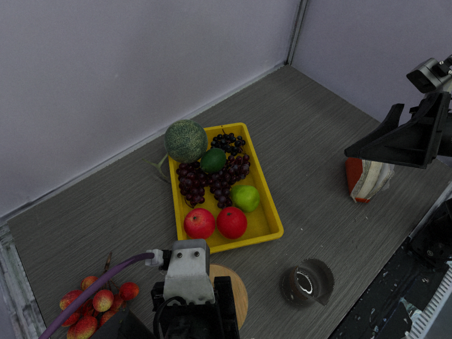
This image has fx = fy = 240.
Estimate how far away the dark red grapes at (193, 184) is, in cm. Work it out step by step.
Actual size ≈ 7.9 cm
Edges: (178, 187), (206, 182)
Size in the image = √((206 - 178)² + (187 - 182)²) = 28 px
Depth = focal length · actual size / size in the image = 240 · 7.9 / 28 = 67.7 cm
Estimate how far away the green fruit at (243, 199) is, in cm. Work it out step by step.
Actual size ≈ 7.4 cm
Edges: (231, 199), (259, 199)
Size in the image = 259 - 231 = 28 px
Depth = focal length · actual size / size in the image = 240 · 7.4 / 28 = 63.4 cm
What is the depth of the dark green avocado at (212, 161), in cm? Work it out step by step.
Actual size ≈ 8.0 cm
Edges: (203, 171), (223, 151)
Size in the image = √((223 - 203)² + (171 - 151)²) = 28 px
Depth = focal length · actual size / size in the image = 240 · 8.0 / 28 = 68.6 cm
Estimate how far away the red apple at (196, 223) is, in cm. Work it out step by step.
Actual size ≈ 7.7 cm
Edges: (183, 223), (215, 223)
Size in the image = 215 - 183 = 32 px
Depth = focal length · actual size / size in the image = 240 · 7.7 / 32 = 57.8 cm
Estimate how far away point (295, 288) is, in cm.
48.1
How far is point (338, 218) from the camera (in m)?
0.663
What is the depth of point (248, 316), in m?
0.536
